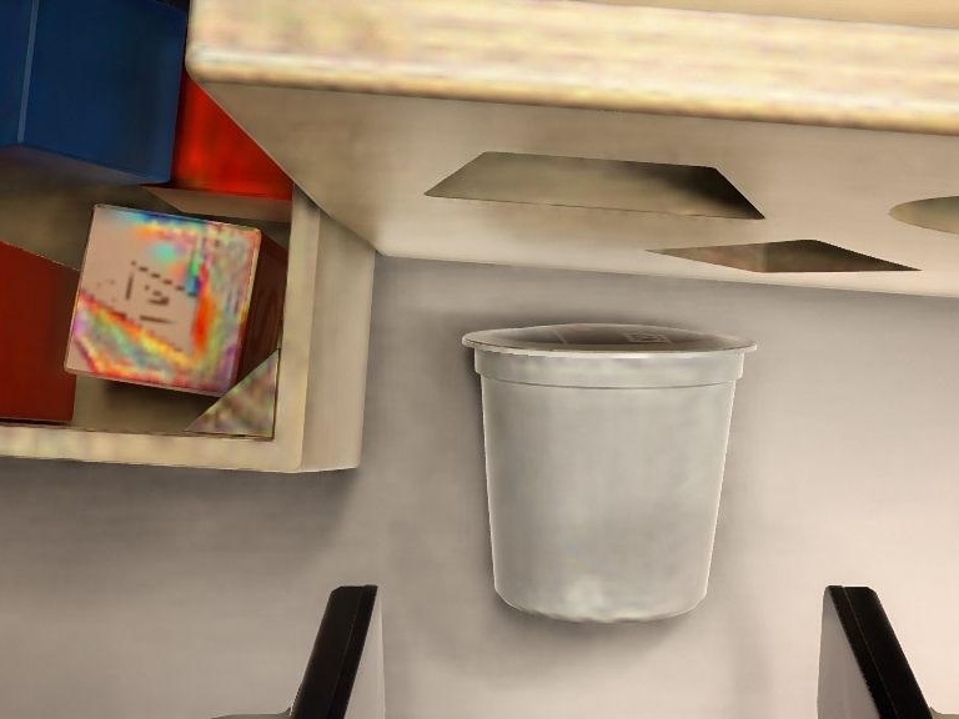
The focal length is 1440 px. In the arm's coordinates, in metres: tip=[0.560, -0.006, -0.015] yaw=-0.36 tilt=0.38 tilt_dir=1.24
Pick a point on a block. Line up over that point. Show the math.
Block: at (127, 311)
Where the gripper would land: (596, 607)
Error right in the image ≈ -0.079 m
Error up in the image ≈ 0.048 m
Image right, in the arm's axes = (cos(yaw), sin(yaw)) = (cos(-0.36), sin(-0.36)) = (0.936, -0.352)
Image up, in the arm's axes = (-sin(yaw), cos(yaw)) = (0.352, 0.936)
Move = error right * image right + error up * image up = -0.079 * (0.936, -0.352) + 0.048 * (0.352, 0.936) = (-0.057, 0.073) m
Goal = tip + move = (0.560, -0.006) + (-0.057, 0.073) = (0.503, 0.067) m
Length of the move = sqrt((-0.057)^2 + 0.073^2) = 0.093 m
Lined up already (within 0.02 m)? 0.093 >= 0.02, so no
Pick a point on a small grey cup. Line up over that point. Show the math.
Small grey cup: at (636, 457)
Where the gripper would land: (596, 607)
Error right in the image ≈ 0.006 m
Error up in the image ≈ 0.025 m
Image right, in the arm's axes = (cos(yaw), sin(yaw)) = (cos(-0.36), sin(-0.36)) = (0.936, -0.352)
Image up, in the arm's axes = (-sin(yaw), cos(yaw)) = (0.352, 0.936)
Move = error right * image right + error up * image up = 0.006 * (0.936, -0.352) + 0.025 * (0.352, 0.936) = (0.014, 0.021) m
Goal = tip + move = (0.560, -0.006) + (0.014, 0.021) = (0.574, 0.015) m
Length of the move = sqrt(0.014^2 + 0.021^2) = 0.025 m
Lined up already (within 0.02 m)? 0.025 >= 0.02, so no
